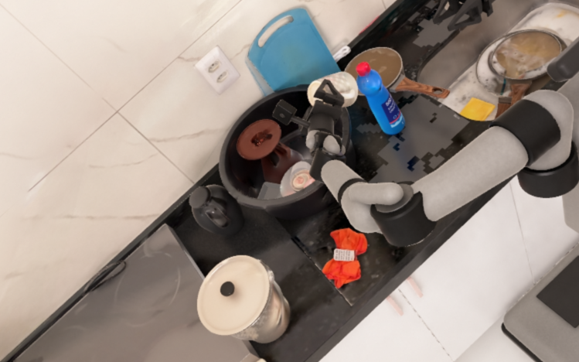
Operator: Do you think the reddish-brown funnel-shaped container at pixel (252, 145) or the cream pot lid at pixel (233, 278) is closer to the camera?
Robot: the cream pot lid
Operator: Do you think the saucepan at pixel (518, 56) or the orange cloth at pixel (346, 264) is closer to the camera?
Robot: the orange cloth
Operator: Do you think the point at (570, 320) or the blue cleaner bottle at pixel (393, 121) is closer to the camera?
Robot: the blue cleaner bottle at pixel (393, 121)
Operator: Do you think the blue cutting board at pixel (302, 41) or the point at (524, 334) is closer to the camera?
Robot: the blue cutting board at pixel (302, 41)
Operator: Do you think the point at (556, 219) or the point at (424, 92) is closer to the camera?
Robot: the point at (424, 92)
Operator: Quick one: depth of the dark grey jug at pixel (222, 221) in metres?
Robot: about 1.45 meters
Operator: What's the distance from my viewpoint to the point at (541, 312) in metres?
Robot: about 1.78 meters
